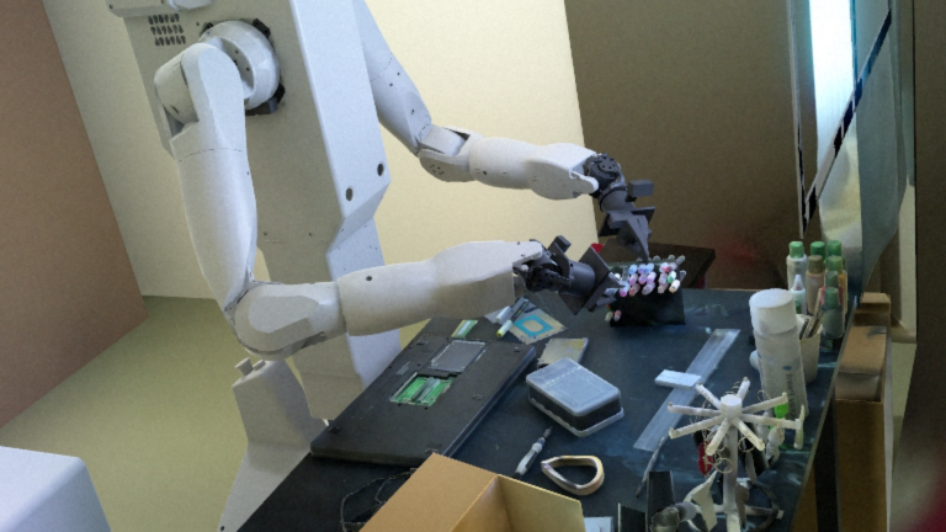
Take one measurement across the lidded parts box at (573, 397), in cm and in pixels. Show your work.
True span ≈ 10.8 cm
Edge pixels: (556, 422), (592, 372)
Apparent span = √((592 - 556)² + (422 - 372)²) = 62 px
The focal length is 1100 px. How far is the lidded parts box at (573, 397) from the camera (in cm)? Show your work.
Depth = focal length × true span / apparent span = 1100 × 10.8 / 62 = 191.6 cm
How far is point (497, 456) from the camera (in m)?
1.787
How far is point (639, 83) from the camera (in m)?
3.271
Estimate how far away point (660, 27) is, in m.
3.169
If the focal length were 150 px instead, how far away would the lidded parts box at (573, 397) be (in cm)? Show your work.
Depth = focal length × true span / apparent span = 150 × 10.8 / 62 = 26.1 cm
